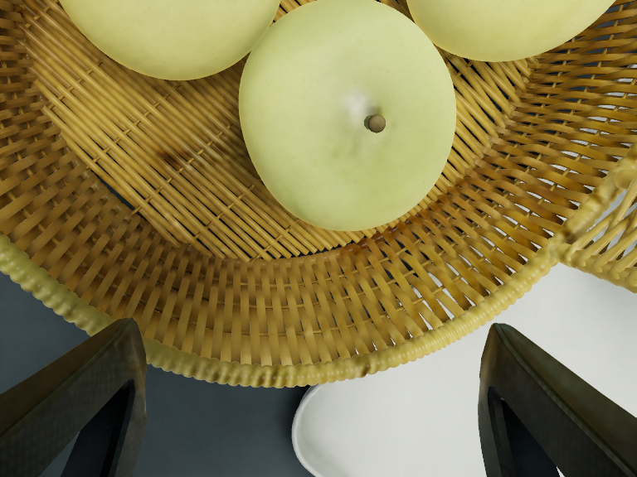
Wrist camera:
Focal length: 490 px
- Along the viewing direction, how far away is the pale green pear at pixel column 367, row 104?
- 13.2 cm.
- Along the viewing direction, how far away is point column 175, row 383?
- 22.9 cm.
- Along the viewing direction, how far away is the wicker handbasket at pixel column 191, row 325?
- 16.3 cm.
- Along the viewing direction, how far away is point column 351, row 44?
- 13.4 cm.
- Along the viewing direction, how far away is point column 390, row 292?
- 18.8 cm.
